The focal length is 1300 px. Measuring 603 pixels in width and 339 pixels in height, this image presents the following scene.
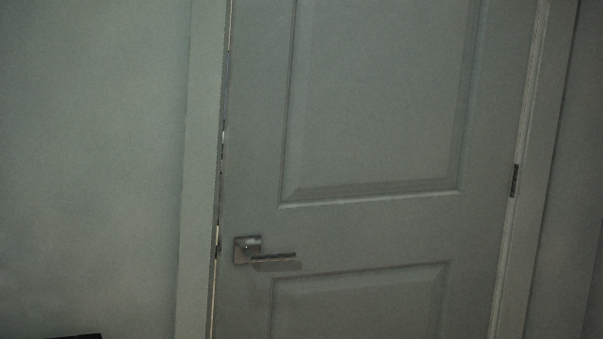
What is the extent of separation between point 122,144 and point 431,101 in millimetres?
741

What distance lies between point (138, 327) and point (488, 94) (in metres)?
1.01

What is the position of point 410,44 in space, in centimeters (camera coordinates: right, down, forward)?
(25.2, -28.9, 300.8)

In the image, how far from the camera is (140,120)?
287.4cm

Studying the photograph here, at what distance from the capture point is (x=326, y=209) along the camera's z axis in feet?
10.15

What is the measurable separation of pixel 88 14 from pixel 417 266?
1.07 metres

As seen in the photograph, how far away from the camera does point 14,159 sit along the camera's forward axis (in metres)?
2.81

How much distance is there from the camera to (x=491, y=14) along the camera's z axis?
10.025ft

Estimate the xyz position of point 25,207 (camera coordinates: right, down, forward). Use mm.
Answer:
(-608, 84, 2865)

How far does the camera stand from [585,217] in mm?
3380

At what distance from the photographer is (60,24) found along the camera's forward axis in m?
2.73

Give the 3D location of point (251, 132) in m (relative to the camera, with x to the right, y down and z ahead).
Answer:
(-0.114, -0.084, 2.942)

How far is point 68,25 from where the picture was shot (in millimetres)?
2740

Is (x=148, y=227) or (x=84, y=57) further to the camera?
(x=148, y=227)

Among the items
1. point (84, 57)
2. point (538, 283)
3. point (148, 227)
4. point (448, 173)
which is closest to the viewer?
point (84, 57)

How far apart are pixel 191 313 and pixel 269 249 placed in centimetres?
24.1

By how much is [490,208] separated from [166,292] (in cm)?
84.4

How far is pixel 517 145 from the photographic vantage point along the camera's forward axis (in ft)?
10.59

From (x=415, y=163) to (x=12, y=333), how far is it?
1027mm

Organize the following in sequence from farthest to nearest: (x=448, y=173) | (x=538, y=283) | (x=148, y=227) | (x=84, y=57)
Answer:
(x=538, y=283)
(x=448, y=173)
(x=148, y=227)
(x=84, y=57)

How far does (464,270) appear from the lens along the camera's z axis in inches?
130.50
